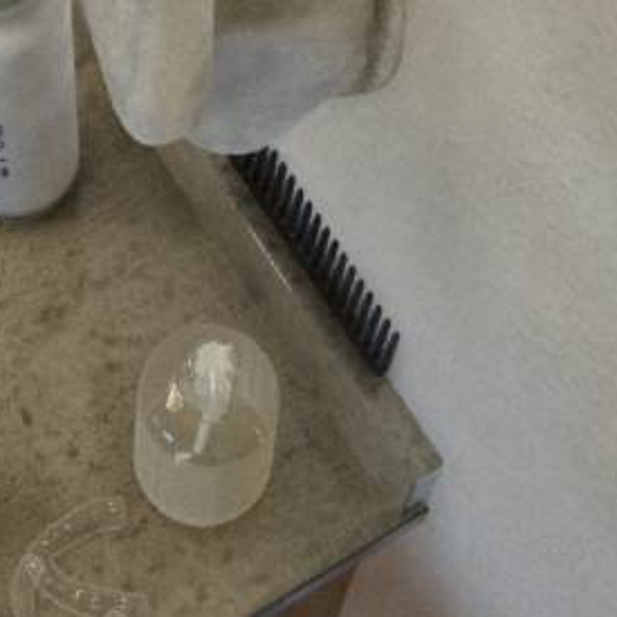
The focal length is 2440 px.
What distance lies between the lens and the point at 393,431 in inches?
48.98

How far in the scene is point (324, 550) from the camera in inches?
51.30

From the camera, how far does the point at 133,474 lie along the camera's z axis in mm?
1310

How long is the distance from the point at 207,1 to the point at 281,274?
0.388 metres

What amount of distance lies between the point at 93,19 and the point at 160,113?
0.062 meters

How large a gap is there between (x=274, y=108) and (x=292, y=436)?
1.038 feet

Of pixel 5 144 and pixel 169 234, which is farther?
pixel 169 234

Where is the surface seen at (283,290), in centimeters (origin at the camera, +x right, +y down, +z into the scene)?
(-1.3, -0.9, 127.6)

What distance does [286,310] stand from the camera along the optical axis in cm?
129.5

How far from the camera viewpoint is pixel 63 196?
1351 mm

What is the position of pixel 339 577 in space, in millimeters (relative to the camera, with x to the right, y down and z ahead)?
(19, 166, 1500)

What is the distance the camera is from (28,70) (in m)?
1.174

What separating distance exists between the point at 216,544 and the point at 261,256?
0.510ft

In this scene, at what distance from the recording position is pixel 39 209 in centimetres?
134.2

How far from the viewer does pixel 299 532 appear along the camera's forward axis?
1.305 metres
